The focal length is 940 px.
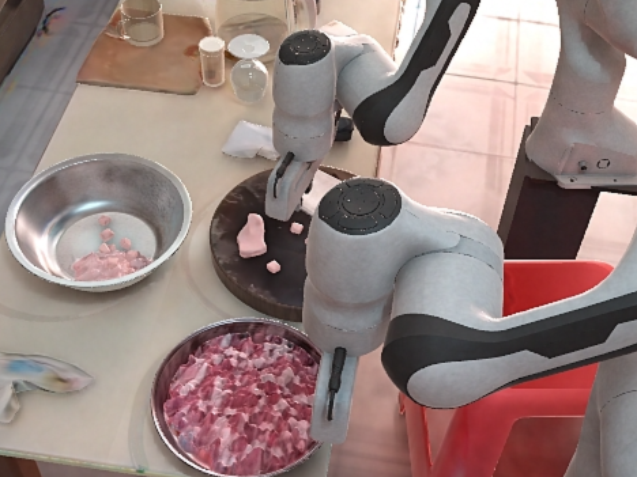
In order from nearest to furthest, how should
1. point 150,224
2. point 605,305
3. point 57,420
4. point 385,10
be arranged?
point 605,305, point 57,420, point 150,224, point 385,10

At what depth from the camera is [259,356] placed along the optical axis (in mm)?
1367

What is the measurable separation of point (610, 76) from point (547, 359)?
92.0 cm

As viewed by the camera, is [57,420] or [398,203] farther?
[57,420]

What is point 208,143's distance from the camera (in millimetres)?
1710

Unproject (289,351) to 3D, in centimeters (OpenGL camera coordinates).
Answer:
(-4.3, -16.6, -137.7)

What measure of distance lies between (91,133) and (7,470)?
0.61 metres

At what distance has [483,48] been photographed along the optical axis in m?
2.69

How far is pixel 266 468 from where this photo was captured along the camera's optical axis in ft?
4.15

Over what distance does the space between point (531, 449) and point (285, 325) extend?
0.70 m

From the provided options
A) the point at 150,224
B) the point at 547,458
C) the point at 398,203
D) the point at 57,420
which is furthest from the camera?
the point at 547,458

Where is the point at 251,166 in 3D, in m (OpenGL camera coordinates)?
(-0.120, 0.129, -1.674)

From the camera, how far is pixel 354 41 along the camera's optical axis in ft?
4.25

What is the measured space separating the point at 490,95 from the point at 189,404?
152.5 centimetres

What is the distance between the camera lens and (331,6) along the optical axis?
2.01 metres

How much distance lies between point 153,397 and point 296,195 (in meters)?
0.35

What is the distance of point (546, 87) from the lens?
2576 millimetres

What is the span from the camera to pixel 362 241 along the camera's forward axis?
2.546 feet

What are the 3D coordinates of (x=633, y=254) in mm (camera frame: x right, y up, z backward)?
(243, -13, -719)

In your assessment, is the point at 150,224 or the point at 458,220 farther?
the point at 150,224

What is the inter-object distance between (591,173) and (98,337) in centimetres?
90.0

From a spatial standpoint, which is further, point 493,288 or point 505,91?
point 505,91

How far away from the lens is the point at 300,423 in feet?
4.24
